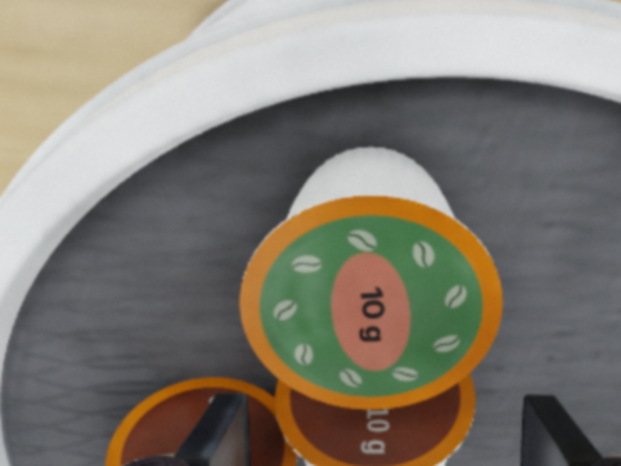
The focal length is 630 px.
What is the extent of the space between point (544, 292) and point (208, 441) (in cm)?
9.9

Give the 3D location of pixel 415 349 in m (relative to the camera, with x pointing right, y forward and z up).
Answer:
(0.021, 0.122, -0.023)

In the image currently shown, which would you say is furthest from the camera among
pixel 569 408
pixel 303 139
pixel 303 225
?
pixel 569 408

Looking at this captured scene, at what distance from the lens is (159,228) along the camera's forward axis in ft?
0.539

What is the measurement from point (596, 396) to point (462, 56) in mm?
115

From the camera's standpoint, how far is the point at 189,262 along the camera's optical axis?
0.169 metres

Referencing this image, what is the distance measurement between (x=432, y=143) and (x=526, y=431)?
0.230 feet

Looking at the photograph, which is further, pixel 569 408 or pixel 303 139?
pixel 569 408

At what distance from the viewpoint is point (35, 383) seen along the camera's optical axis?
0.628 ft

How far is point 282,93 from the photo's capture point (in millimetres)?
135

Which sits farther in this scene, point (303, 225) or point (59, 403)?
point (59, 403)

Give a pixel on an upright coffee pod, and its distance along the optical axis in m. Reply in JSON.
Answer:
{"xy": [367, 258], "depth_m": 0.113}

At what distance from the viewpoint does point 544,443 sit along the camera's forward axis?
0.119 meters

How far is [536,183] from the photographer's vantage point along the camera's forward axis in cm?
15.0

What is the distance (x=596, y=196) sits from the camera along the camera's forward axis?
0.150 m

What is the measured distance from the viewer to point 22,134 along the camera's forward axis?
0.349 m

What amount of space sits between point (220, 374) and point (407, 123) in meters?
0.093

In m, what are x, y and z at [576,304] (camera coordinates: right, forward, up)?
(0.073, 0.166, -0.020)
